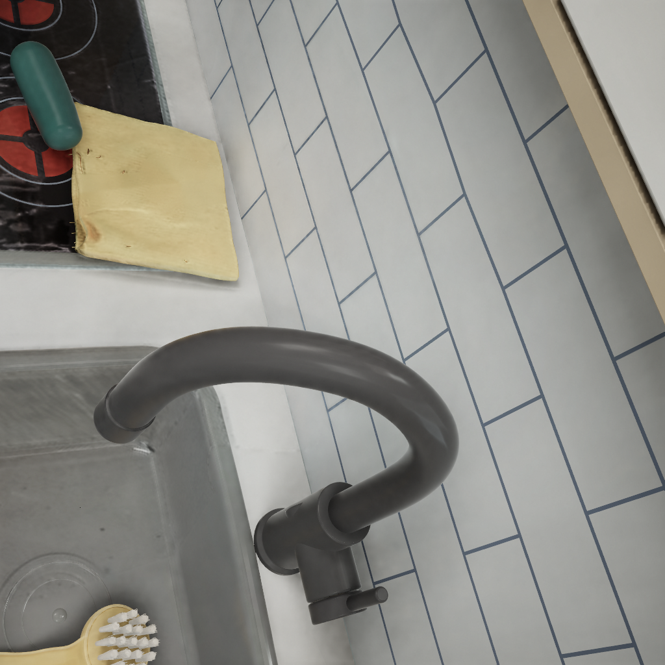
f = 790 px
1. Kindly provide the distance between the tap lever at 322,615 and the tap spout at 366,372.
The vector from the tap lever at 322,615 to the tap spout at 366,372 has a length of 0.170 m.
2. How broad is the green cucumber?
To fit around the green cucumber, the fingers should spread 0.026 m.
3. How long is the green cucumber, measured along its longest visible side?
The overall length of the green cucumber works out to 0.068 m.
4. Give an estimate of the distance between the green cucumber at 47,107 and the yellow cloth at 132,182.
The direct distance between the green cucumber at 47,107 and the yellow cloth at 132,182 works out to 0.063 m.
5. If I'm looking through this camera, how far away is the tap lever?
From the viewpoint of this photo, the tap lever is 0.391 m away.
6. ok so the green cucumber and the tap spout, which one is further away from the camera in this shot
Of the two, the green cucumber and the tap spout, the farther is the green cucumber.
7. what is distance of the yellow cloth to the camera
The camera is separated from the yellow cloth by 0.483 m.
